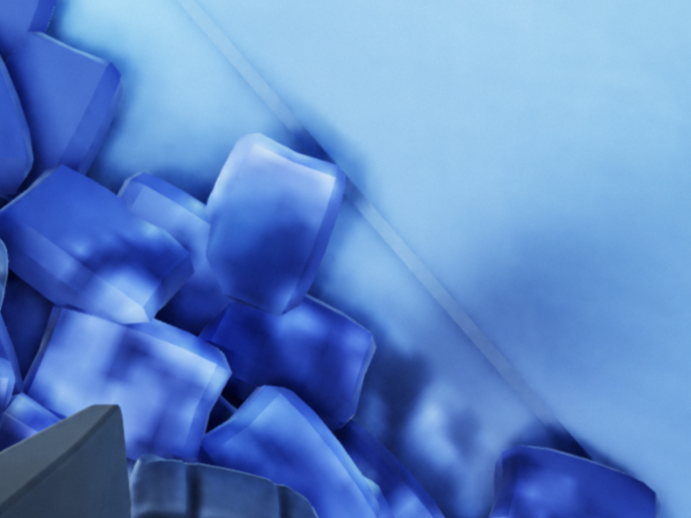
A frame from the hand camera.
depth to the spot at pixel <441, 264> = 32.7 cm
depth to the spot at pixel <427, 66> = 26.9 cm
depth to the spot at pixel <351, 126> = 31.4 cm
depth to the spot at pixel <569, 215> = 26.5 cm
depth to the spot at pixel <274, 475> = 27.9 cm
depth to the spot at pixel <9, 83> = 29.5 cm
